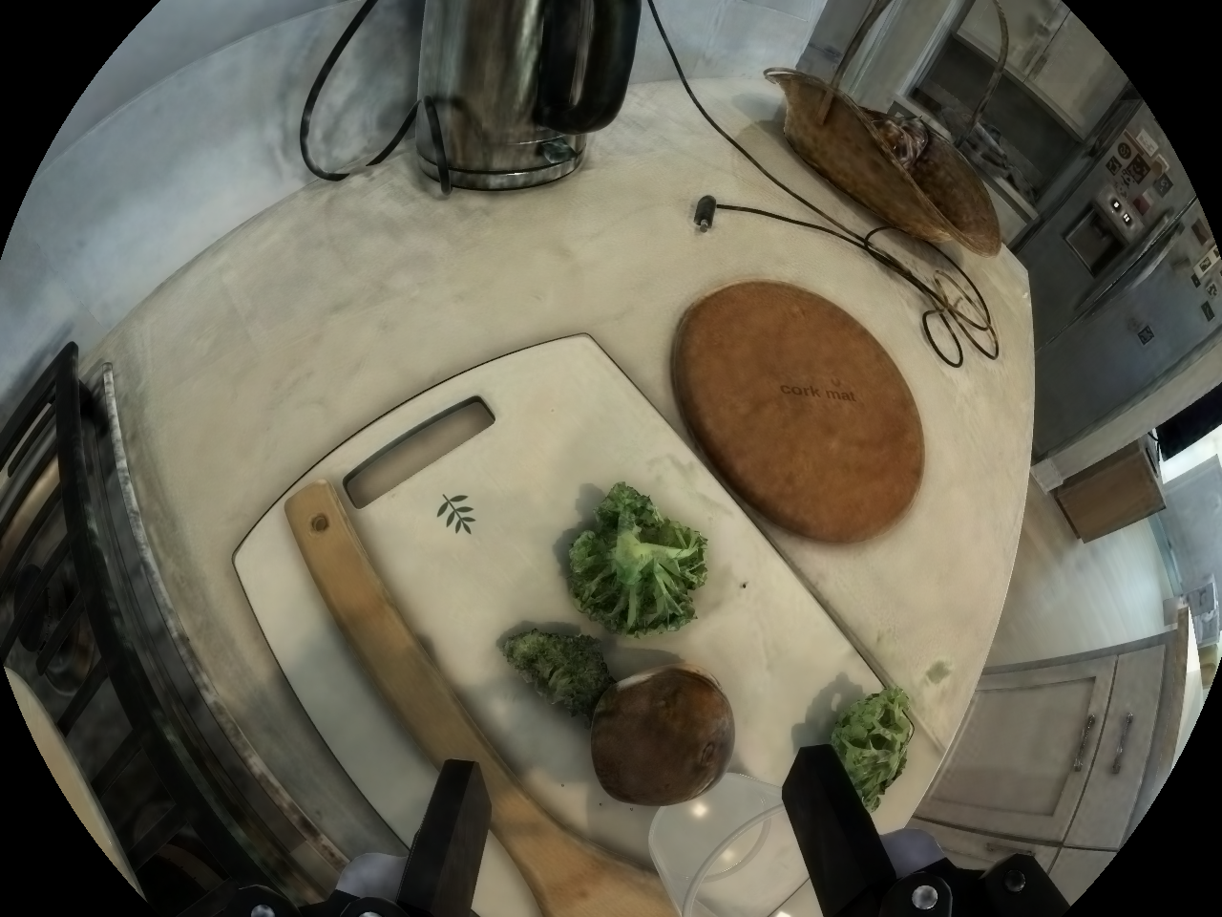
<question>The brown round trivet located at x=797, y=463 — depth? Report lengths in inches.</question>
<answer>~8.7 in</answer>
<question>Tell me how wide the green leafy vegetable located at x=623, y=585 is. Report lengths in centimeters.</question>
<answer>~5.2 cm</answer>
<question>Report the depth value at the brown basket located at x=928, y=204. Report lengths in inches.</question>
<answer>~12.0 in</answer>
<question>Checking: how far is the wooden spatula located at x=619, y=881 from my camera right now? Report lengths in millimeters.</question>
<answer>~120 mm</answer>
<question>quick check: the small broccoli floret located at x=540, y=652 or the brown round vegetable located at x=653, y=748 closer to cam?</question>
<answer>the brown round vegetable</answer>
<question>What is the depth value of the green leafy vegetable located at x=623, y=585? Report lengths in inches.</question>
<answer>~6.1 in</answer>
